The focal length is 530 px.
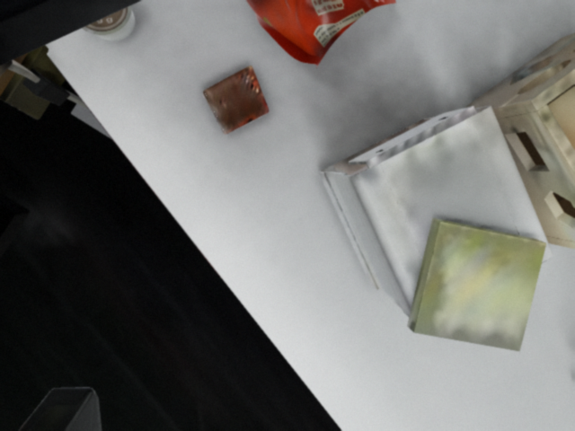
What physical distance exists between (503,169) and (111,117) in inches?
13.05

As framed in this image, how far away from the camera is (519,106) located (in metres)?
0.390

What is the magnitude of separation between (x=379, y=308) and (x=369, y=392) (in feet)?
0.281

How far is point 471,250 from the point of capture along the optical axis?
36.5cm

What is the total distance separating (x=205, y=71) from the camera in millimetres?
482

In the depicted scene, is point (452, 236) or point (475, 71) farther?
point (475, 71)

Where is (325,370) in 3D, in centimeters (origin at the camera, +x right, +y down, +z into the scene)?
(3.7, 15.2, 51.9)

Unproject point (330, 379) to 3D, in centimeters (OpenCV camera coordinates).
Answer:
(4.2, 16.1, 52.1)

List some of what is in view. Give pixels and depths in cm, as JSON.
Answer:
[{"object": "white plastic box", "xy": [404, 171], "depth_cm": 36.7}]

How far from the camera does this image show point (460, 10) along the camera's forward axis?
19.91 inches

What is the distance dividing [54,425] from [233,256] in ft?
1.386

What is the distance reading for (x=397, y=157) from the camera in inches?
14.38

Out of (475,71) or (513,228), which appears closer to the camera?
(513,228)

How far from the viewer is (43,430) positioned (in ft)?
0.249

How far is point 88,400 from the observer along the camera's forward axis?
0.084m

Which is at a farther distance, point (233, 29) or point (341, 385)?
point (341, 385)

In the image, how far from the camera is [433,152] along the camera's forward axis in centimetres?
36.8

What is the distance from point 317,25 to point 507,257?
0.226 m
